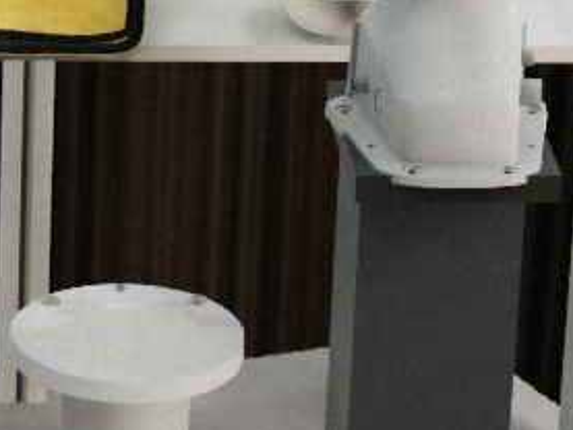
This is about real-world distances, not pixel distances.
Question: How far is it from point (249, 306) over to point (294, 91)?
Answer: About 0.8 feet.

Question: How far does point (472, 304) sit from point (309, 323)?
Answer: About 3.9 feet.

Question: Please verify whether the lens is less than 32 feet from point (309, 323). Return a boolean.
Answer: True

